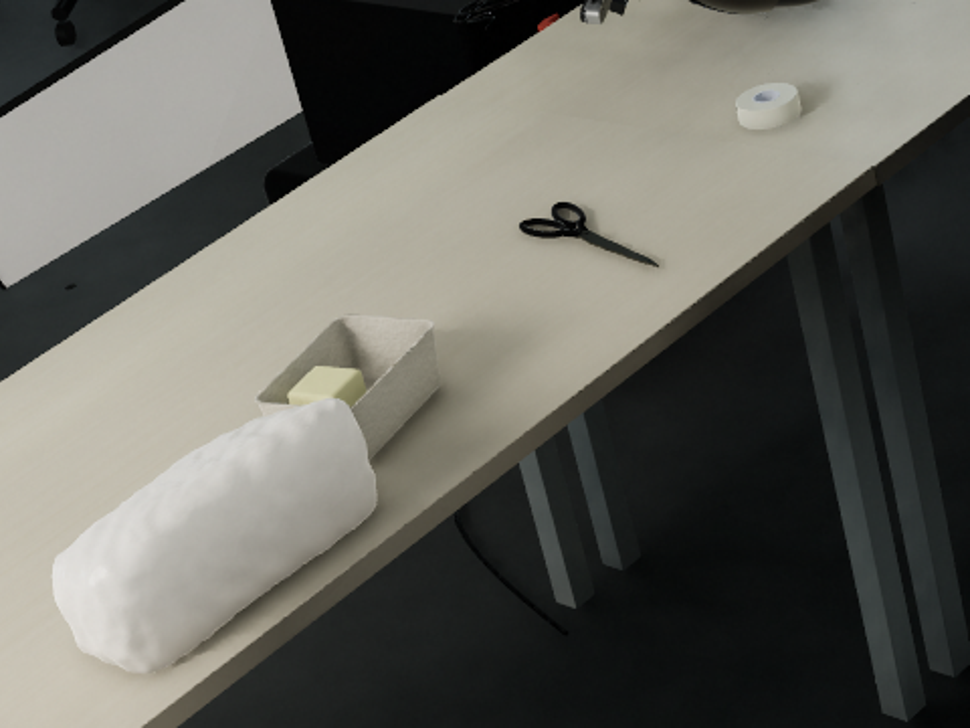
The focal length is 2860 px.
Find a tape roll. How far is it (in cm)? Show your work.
Pixel: (758, 110)
Edges: (735, 106), (799, 106)
Size in pixels = 799 - 735 = 64 px
Physical size ≈ 7.5 cm
Distance = focal length × physical size / size in pixels = 2860 × 7.5 / 64 = 335.2 cm
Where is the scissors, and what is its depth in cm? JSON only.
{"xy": [578, 231], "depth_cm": 321.7}
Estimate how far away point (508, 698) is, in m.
3.800
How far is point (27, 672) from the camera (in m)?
2.730
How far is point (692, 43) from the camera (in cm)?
362.1
